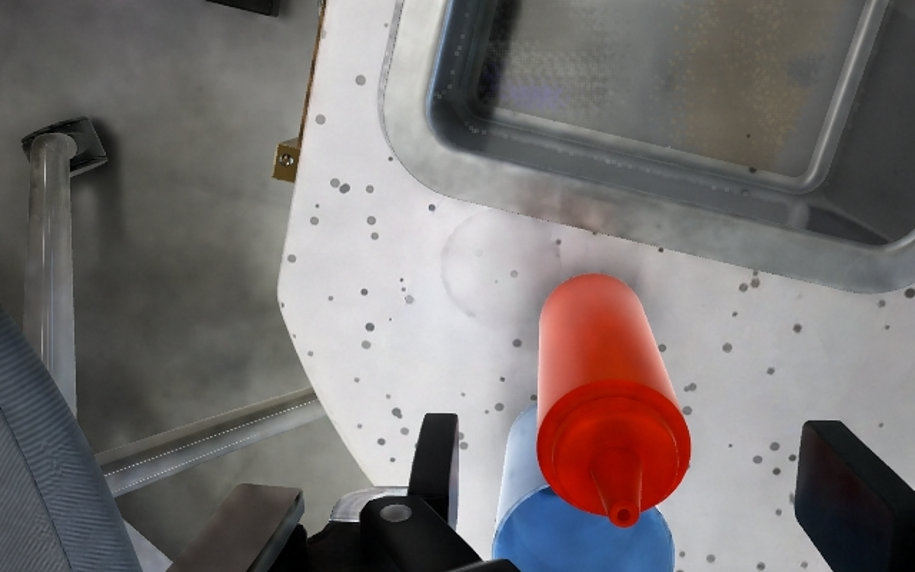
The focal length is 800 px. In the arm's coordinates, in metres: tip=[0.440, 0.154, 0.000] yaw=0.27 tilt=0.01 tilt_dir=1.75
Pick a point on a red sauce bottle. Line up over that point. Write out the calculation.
Red sauce bottle: at (608, 345)
Going straight down, the gripper lands at: (617, 425)
Offset right in the picture: about 0.001 m
Offset up in the picture: about 0.008 m
Picture right, in the arm's axes = (cos(yaw), sin(yaw)) = (cos(0.27), sin(0.27)) = (0.964, 0.267)
Picture up, in the arm's axes = (-sin(yaw), cos(yaw)) = (-0.267, 0.964)
Move = offset right * picture right + offset up * picture up = 0.001 * (0.964, 0.267) + 0.008 * (-0.267, 0.964) = (-0.001, 0.008) m
Target = tip + move = (0.440, 0.154) + (-0.001, 0.008) = (0.439, 0.162) m
Distance to move = sqrt((-0.001)^2 + 0.008^2) = 0.008 m
Lined up already (within 0.02 m)? 0.008 < 0.02, so yes
